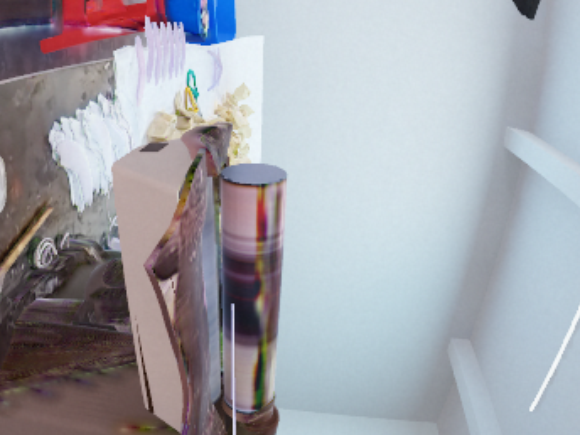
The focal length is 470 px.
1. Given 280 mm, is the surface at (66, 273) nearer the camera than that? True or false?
false
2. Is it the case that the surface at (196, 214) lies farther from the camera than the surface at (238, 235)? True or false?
false
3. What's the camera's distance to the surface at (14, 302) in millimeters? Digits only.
385
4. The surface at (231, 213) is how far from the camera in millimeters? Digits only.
249
